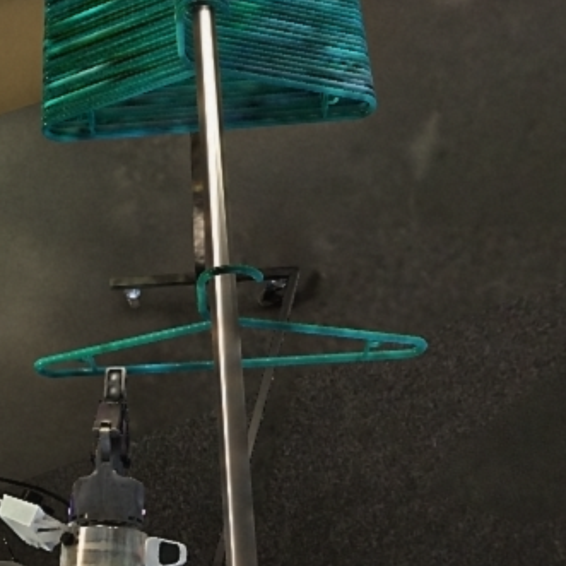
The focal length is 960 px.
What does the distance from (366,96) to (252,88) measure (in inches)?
6.02

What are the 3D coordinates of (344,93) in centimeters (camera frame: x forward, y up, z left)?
(119.8, 23.3, -7.3)

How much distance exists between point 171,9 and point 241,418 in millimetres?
583

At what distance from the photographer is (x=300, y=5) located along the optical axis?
1238mm

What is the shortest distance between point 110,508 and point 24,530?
0.095 m

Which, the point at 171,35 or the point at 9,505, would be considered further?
the point at 171,35

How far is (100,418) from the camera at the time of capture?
96.6 centimetres

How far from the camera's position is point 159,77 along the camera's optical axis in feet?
3.768

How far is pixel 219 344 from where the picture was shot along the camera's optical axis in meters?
0.861

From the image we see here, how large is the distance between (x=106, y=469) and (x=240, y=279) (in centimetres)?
158.1

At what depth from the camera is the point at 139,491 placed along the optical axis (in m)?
0.974

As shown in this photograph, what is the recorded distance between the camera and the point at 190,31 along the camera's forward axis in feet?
3.745

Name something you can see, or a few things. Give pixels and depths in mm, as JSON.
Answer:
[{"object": "teal hanger", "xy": [281, 325], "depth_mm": 970}]

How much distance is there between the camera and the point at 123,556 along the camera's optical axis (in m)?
0.923

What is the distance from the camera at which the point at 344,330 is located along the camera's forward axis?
99.9cm

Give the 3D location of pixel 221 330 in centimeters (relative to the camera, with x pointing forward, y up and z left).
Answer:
(86.6, -4.3, 5.6)
